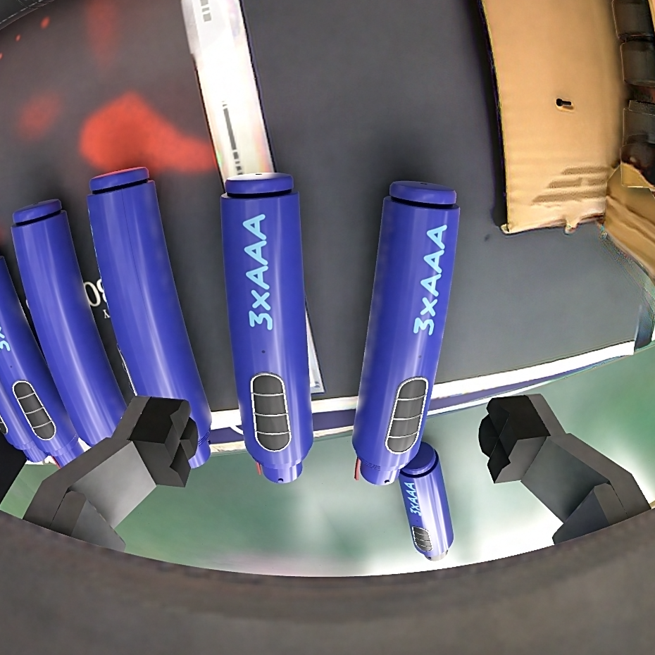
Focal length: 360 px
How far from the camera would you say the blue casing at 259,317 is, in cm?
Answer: 14.6 centimetres.
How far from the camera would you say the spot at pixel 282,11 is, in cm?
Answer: 11.1 centimetres.
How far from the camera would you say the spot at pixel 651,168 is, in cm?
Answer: 10.8 centimetres.
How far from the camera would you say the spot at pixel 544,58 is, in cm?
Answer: 10.8 centimetres.
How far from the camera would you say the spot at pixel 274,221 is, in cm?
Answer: 13.0 centimetres.
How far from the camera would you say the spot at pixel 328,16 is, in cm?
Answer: 11.3 centimetres.
